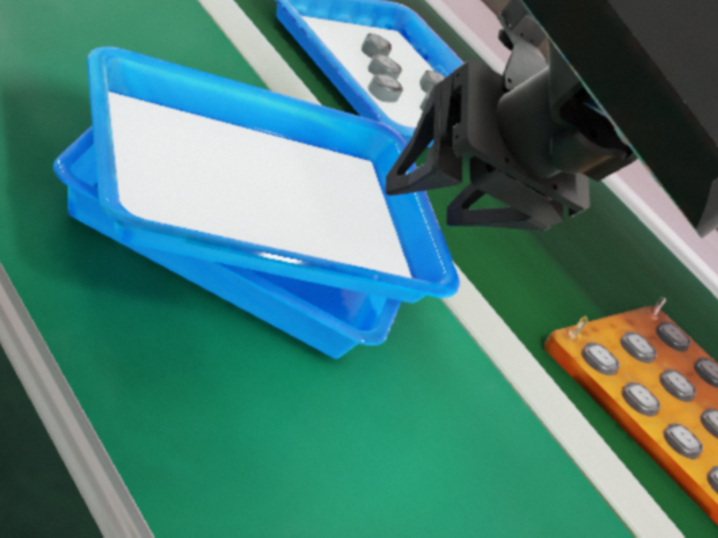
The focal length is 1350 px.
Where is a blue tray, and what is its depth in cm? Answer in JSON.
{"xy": [294, 125], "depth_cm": 88.6}
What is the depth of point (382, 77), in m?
1.131
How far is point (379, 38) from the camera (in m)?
1.201
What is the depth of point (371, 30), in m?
1.247
